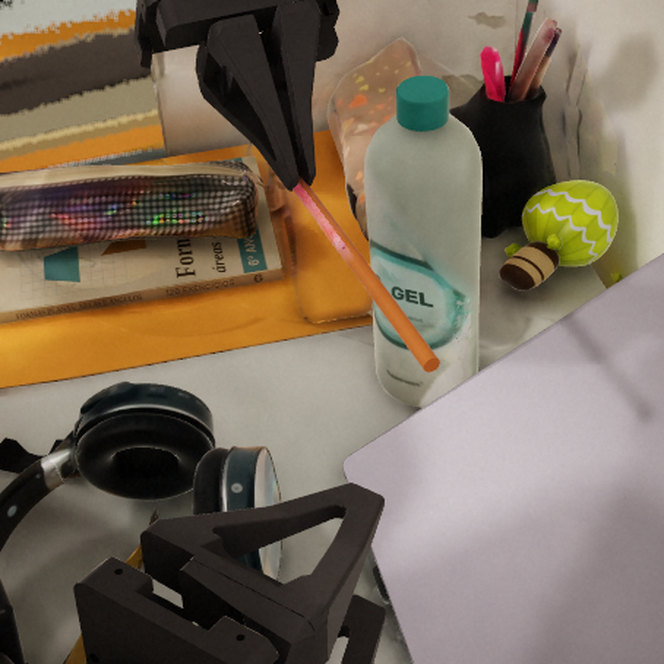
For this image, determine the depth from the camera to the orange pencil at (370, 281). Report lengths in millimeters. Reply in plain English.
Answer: It's roughly 564 millimetres from the lens.
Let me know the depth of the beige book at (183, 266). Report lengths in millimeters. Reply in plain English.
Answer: 927 millimetres or so.
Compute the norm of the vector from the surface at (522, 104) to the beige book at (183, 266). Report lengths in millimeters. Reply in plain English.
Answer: Estimated: 260 millimetres.
